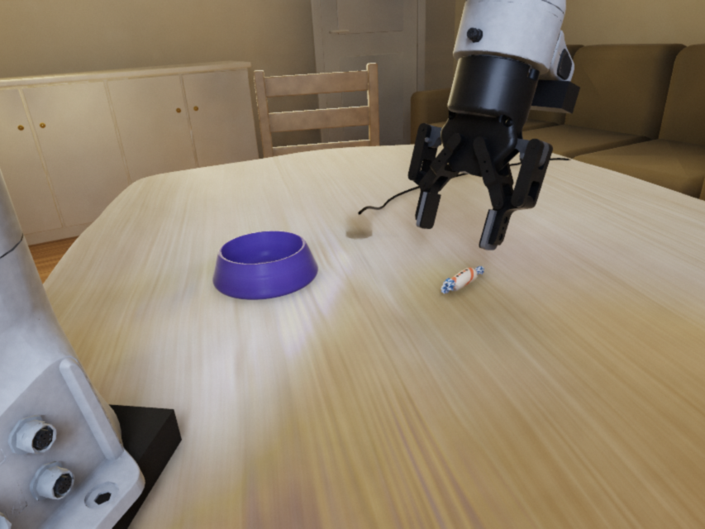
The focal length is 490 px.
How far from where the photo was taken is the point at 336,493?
0.967 ft

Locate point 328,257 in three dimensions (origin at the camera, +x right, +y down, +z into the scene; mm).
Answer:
(-30, -9, 609)

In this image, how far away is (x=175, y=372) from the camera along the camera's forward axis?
0.411 metres

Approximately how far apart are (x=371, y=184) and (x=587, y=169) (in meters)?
0.401

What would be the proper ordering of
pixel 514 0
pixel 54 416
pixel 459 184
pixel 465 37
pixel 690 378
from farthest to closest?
pixel 459 184 → pixel 465 37 → pixel 514 0 → pixel 690 378 → pixel 54 416

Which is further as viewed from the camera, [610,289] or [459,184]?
[459,184]

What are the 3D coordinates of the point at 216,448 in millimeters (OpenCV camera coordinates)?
(-92, 124, 332)

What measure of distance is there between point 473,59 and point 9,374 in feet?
1.343

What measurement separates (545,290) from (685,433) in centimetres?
20.2

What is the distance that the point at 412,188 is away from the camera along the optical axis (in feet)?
2.760

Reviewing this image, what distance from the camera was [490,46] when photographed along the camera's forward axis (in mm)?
419

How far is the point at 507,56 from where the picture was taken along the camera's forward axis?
42.3 centimetres

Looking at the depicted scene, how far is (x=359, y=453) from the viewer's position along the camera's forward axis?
32.2 cm

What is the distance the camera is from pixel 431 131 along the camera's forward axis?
0.509 metres

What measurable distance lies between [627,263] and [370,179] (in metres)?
0.485

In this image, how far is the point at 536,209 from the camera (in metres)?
0.729

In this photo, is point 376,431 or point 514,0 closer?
point 376,431
